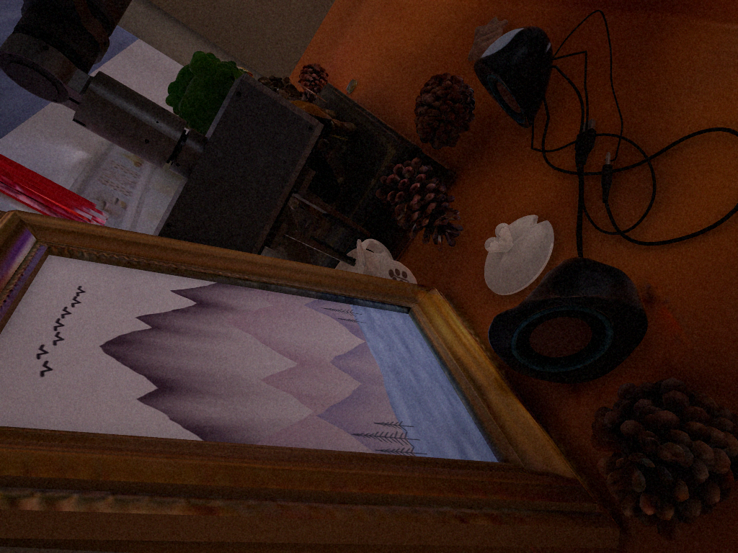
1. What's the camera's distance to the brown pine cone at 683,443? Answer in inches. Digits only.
9.7
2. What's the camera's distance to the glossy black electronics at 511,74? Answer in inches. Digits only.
20.7
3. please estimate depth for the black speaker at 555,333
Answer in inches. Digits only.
13.8
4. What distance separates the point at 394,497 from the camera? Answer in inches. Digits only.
11.0
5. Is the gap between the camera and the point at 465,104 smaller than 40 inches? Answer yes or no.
yes
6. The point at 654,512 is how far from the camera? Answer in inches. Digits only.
9.3
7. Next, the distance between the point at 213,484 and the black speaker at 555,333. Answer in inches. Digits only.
8.4
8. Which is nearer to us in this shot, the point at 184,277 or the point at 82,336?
point at 82,336
